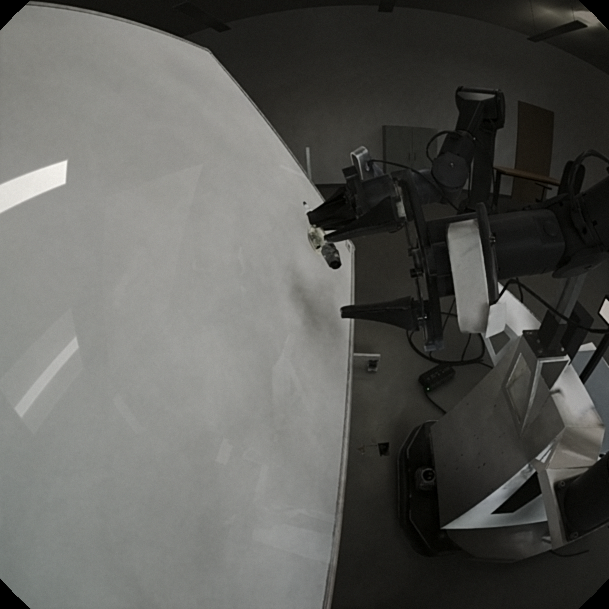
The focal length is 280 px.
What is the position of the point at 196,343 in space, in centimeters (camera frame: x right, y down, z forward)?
(-9.8, 3.5, 24.1)

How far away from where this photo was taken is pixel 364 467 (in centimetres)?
93.1

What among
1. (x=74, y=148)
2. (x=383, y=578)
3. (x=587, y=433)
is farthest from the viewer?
(x=383, y=578)

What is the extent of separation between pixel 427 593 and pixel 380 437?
0.659m

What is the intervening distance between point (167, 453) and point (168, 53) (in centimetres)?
74.2

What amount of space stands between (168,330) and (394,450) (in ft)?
3.431

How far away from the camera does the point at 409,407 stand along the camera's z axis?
113.2 centimetres

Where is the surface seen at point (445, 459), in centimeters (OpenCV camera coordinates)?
(42.9, 47.1, 69.5)

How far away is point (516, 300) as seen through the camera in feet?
1.866

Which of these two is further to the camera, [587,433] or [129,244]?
[587,433]

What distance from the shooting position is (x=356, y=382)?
1.291 m

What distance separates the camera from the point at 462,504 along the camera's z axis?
0.528 meters

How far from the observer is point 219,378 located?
24.7 cm

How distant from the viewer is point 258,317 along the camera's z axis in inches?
13.36

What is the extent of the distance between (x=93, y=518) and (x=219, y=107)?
0.702 metres

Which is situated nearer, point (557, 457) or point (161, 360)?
point (161, 360)

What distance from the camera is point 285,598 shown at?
164 mm
